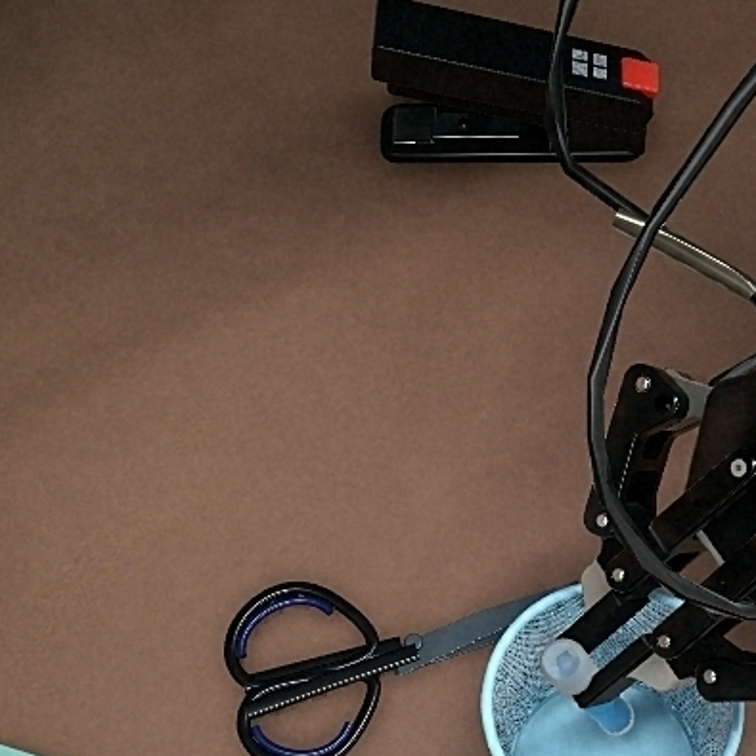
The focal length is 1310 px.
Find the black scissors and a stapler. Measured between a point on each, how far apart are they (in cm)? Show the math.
Black scissors: at (431, 647), depth ≈ 58.5 cm
Stapler: at (422, 56), depth ≈ 63.1 cm
Gap across the image ≈ 28.2 cm
Depth gap = 63.1 − 58.5 = 4.6 cm
Straight-line distance = √(gap across the image² + depth gap²) = √(28.2² + 4.6²) = 28.6 cm
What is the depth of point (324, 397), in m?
0.645
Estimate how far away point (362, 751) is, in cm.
57.1
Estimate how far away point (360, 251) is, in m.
0.680
